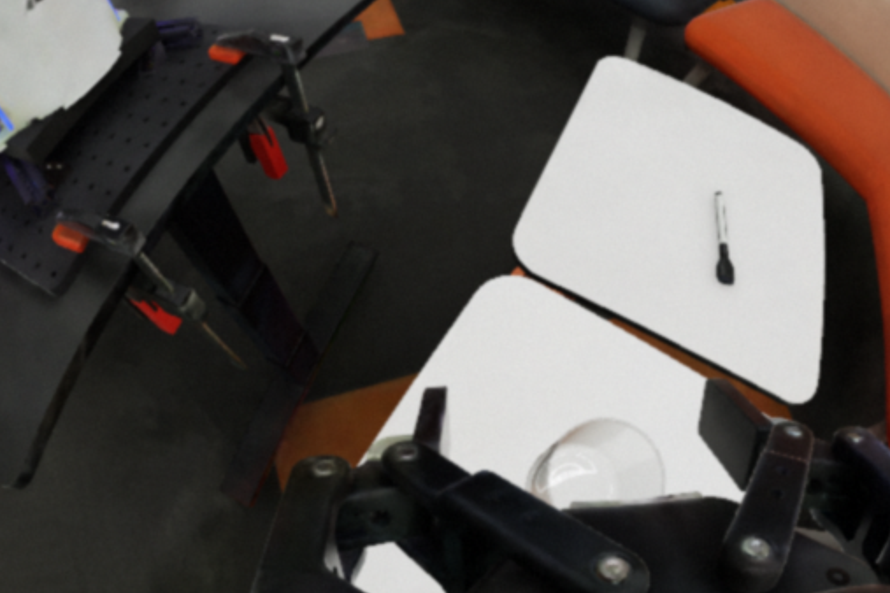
### What's the fingertip-to-target distance if the target is the table @ (652,190), in centimetres? Answer in JSON.
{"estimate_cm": 41.2}

### What's the horizontal offset of the surface at (18,264) from the tool tip in this view, in centimetres? Answer in JSON. Positive means right.
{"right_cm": -39.8}

### How far left/right must the TCP travel to sit in line with the surface at (650,423), in centimetres? Answer in JSON. Count right as positive.
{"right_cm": 11.6}

### fingers to the surface at (692,307) how far
(Unit: centimetres) Answer in JSON.
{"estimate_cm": 33.7}

### How far does the arm still need to advance before the fingertips are even with the surface at (650,423), in centimetres? Answer in JSON.
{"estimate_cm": 20.4}

### If the hand keeps moving straight where it points, how far until the fingertips are level with the surface at (18,264), in centimetres? Answer in JSON.
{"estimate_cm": 12.5}

